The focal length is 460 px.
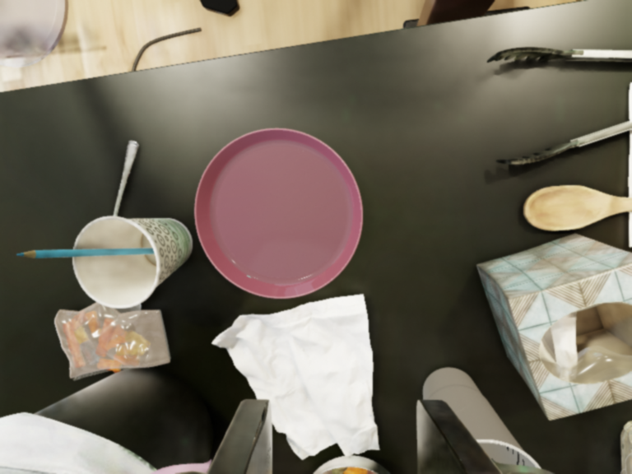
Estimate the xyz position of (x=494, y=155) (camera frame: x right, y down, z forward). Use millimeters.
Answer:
(190, -86, 487)

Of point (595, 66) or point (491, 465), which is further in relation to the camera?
point (595, 66)

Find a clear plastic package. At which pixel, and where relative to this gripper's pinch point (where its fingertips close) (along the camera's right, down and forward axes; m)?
(104, 341), offset (-0.259, 0.076, 0.439)

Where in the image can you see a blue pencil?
(110,251)

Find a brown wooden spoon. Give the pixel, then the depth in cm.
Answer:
[577, 204], 47.6 cm

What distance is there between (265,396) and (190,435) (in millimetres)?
97

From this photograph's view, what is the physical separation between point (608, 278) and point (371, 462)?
31.5 cm

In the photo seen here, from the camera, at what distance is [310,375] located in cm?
54.0

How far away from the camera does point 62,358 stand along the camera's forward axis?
0.588 m

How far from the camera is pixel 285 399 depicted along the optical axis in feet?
1.820

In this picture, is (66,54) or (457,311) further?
(66,54)

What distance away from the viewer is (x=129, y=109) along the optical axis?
526 mm

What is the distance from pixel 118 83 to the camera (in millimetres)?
523

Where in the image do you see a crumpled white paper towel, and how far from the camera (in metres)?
(301, 378), 0.545 metres

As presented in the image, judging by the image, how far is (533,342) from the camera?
38.1 centimetres

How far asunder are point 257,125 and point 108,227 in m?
0.191

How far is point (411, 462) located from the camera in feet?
1.814

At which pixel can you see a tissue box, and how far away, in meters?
(587, 275), 0.370 meters

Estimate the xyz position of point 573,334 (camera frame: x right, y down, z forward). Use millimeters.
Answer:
(238, 90, 424)

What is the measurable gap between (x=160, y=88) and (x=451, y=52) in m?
0.320

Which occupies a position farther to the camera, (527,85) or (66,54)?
(66,54)

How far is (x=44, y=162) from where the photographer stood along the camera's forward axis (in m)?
0.548

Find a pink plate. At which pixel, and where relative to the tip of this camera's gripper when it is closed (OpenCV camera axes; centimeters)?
(263, 220), offset (-6.6, -6.8, 41.2)
